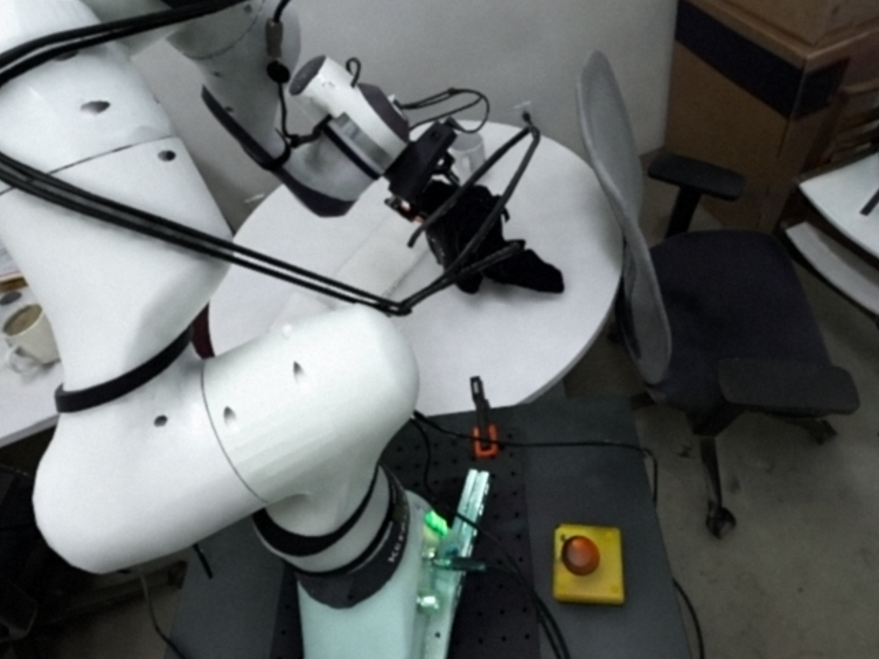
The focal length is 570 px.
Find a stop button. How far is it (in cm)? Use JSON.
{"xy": [578, 558], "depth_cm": 58.2}
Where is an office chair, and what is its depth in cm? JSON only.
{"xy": [697, 360], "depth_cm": 125.9}
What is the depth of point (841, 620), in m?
1.308
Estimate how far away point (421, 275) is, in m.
1.186
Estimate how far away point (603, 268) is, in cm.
112.5
